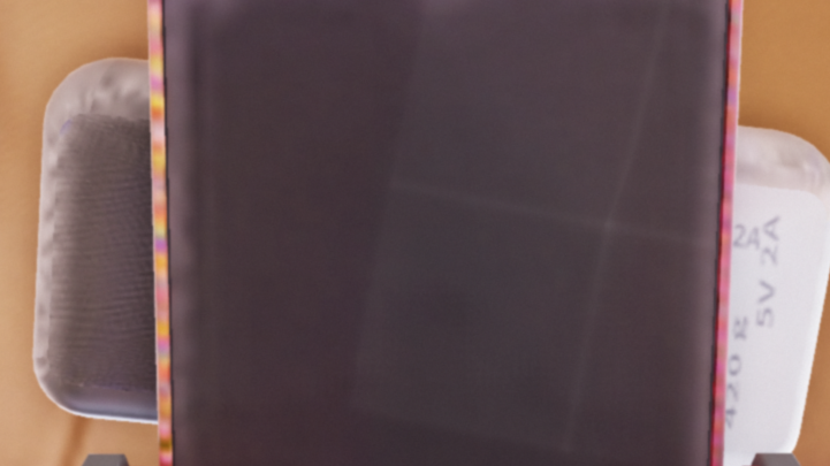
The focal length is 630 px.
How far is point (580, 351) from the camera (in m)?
0.09
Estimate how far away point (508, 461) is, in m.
0.09
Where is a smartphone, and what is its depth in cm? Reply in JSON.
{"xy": [381, 460], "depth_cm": 8.6}
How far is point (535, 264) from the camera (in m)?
0.08
